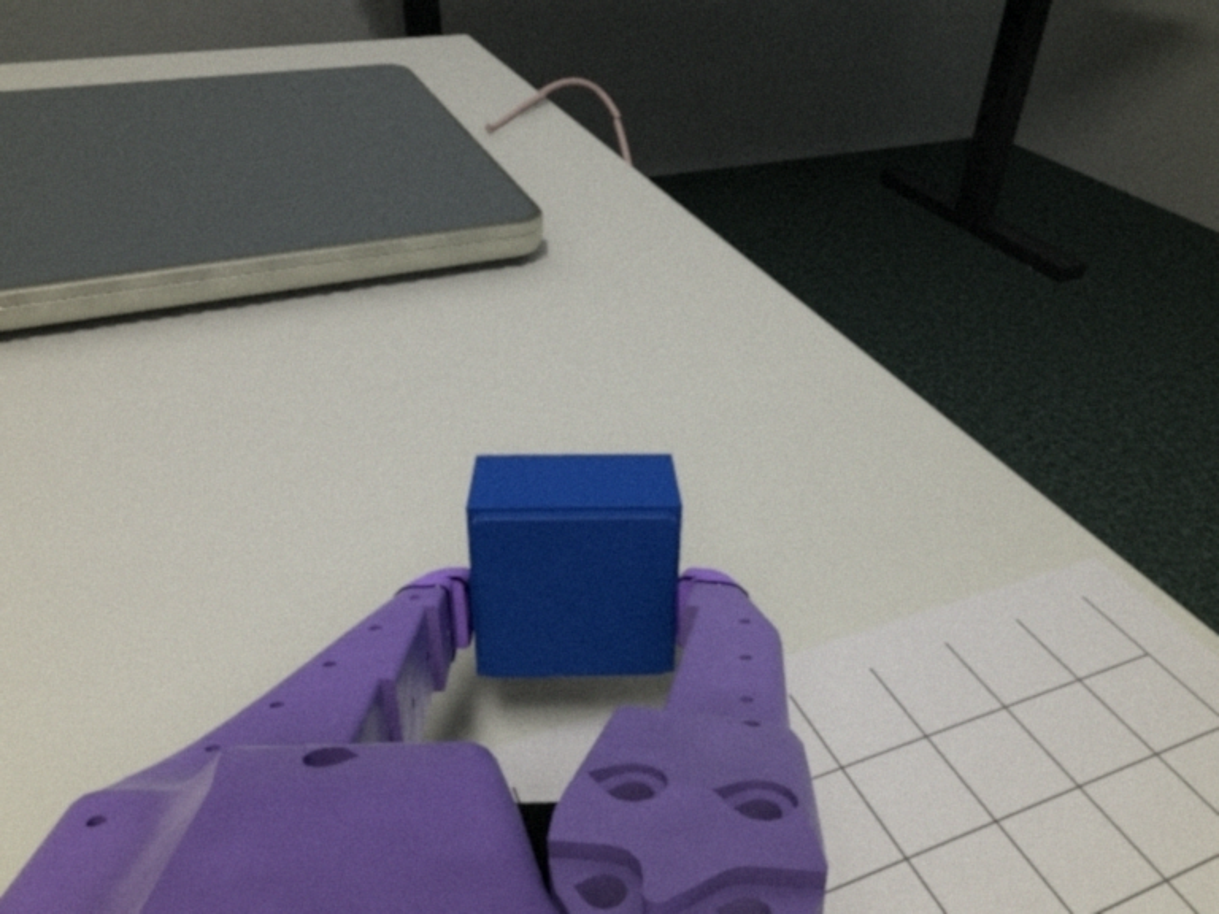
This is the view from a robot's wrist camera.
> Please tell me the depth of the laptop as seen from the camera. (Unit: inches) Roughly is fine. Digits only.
13
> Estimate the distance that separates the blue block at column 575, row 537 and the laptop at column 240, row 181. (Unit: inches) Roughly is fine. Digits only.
10
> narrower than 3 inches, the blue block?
yep
